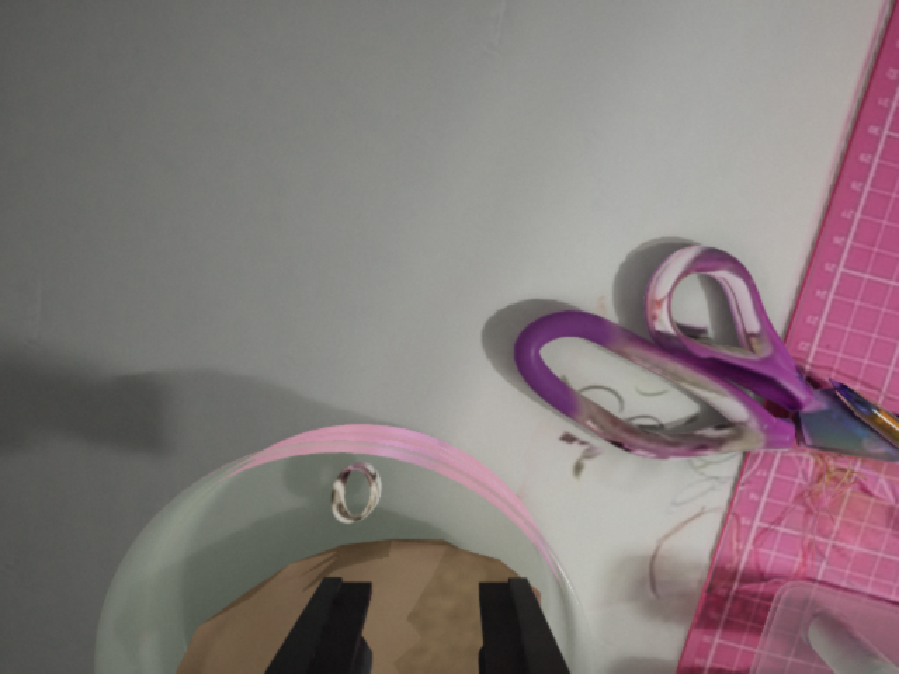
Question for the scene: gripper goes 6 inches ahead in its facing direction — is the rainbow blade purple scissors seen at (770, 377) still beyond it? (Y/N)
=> N.
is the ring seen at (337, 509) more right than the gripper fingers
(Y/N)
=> N.
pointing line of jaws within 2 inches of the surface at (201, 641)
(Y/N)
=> N.
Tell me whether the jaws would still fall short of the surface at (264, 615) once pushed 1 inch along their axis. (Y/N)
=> Y.
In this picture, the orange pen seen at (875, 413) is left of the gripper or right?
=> right
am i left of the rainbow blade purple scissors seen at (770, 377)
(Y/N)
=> Y.
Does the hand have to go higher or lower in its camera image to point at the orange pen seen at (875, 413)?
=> up
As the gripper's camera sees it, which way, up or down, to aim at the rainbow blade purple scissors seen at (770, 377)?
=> up
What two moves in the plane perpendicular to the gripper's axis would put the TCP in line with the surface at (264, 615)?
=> 2.3 inches to the left / 1.3 inches down.
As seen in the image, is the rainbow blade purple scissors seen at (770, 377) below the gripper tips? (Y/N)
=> N.
